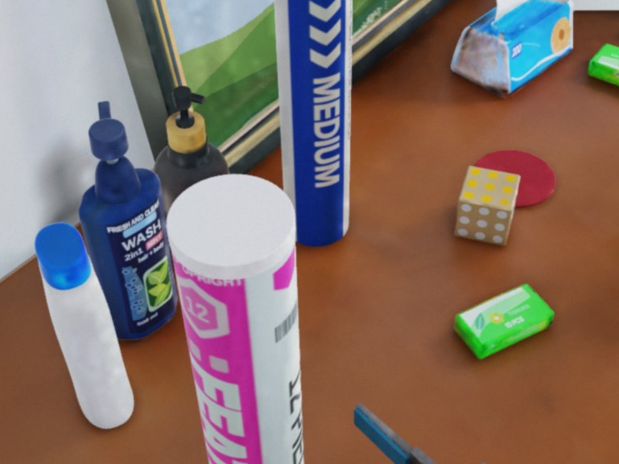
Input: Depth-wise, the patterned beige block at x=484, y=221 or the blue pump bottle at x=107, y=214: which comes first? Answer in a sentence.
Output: It's the blue pump bottle.
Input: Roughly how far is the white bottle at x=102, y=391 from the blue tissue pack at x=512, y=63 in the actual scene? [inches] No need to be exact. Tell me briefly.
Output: 25in or so.
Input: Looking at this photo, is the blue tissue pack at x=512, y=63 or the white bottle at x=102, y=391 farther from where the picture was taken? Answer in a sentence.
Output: The blue tissue pack is farther.
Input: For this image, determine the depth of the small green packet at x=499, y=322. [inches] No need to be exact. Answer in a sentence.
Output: Its depth is about 38in.
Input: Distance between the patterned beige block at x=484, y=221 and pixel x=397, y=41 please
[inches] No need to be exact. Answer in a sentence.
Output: I get 14in.
